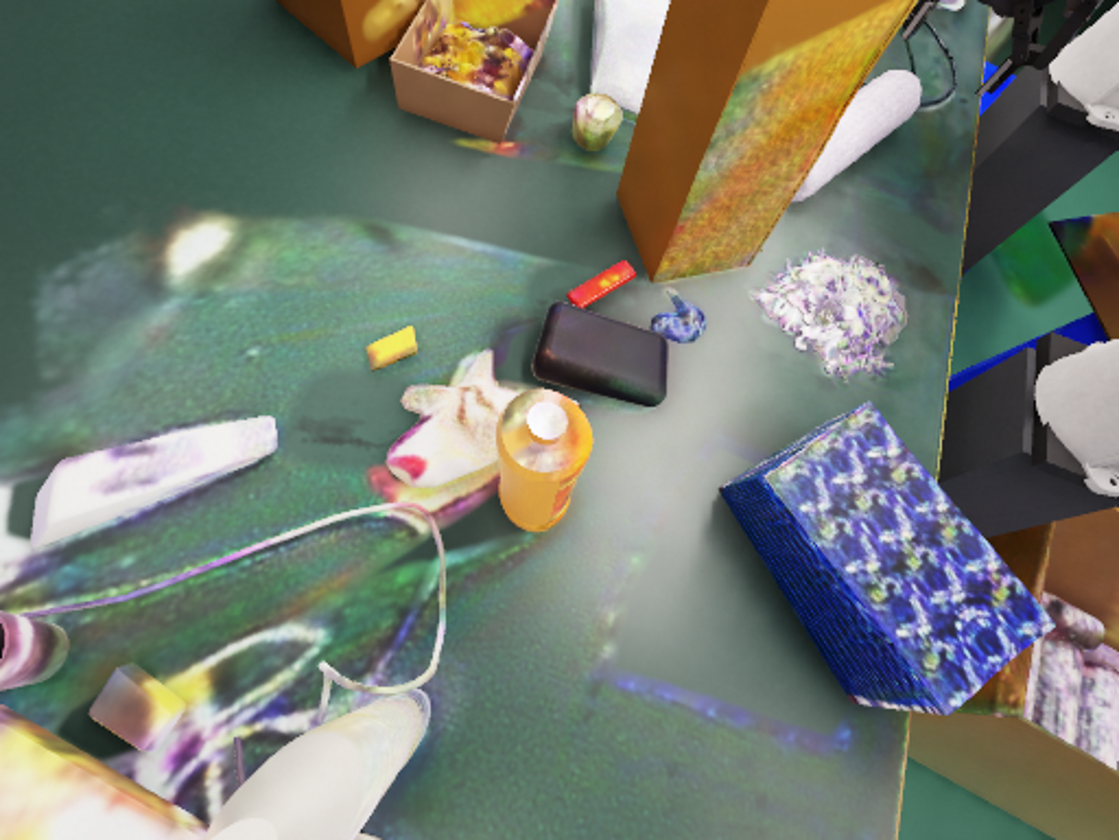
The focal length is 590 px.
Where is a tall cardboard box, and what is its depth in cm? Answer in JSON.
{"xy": [711, 160], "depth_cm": 49.8}
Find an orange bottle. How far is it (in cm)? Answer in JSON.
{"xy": [540, 504], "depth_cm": 44.8}
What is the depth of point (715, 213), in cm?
56.8
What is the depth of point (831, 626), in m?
0.489
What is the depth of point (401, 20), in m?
0.724
